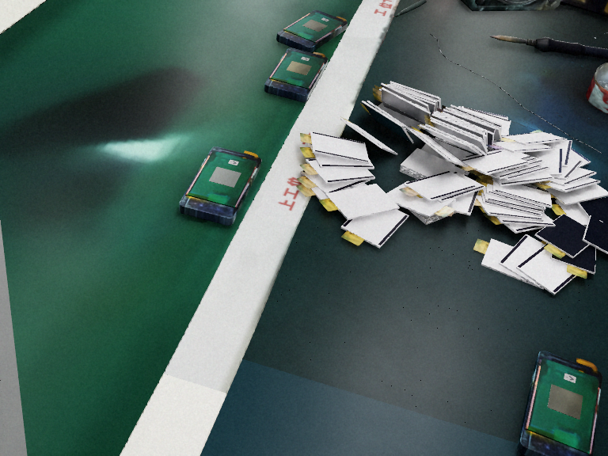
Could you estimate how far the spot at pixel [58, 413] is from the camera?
That's 595 mm.
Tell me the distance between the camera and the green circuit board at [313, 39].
Estimated at 1094 mm.
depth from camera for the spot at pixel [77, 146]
That's 853 mm.
